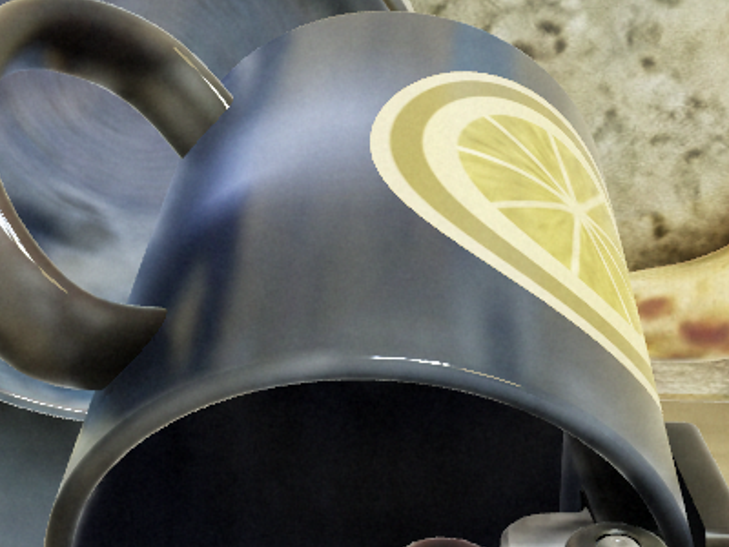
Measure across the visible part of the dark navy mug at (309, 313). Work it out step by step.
Physical size ≈ 8.5 cm
Edges: (32, 379), (619, 240)
Size in the image = √((619 − 32)² + (379 − 240)²) = 603 px
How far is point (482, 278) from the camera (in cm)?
13.4
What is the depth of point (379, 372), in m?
0.12
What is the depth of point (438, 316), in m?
0.12
